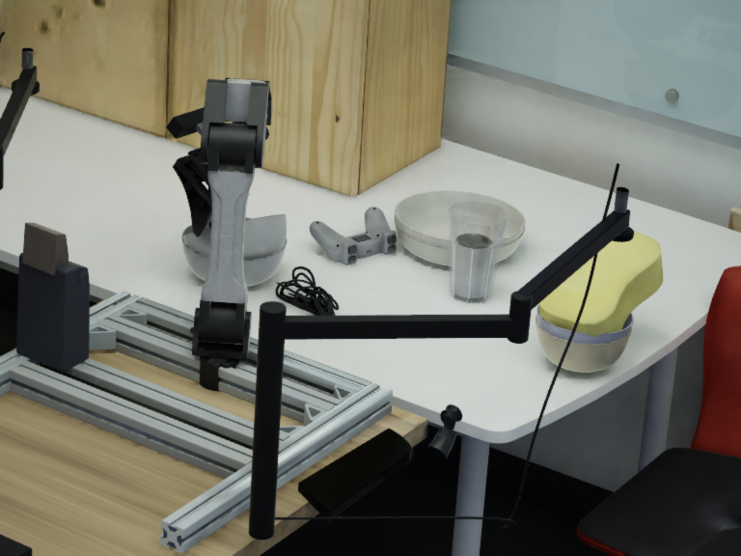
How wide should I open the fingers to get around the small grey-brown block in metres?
Roughly 0.07 meters
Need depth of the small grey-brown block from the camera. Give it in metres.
Roughly 3.78 meters
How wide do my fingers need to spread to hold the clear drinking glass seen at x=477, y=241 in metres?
Roughly 0.08 meters
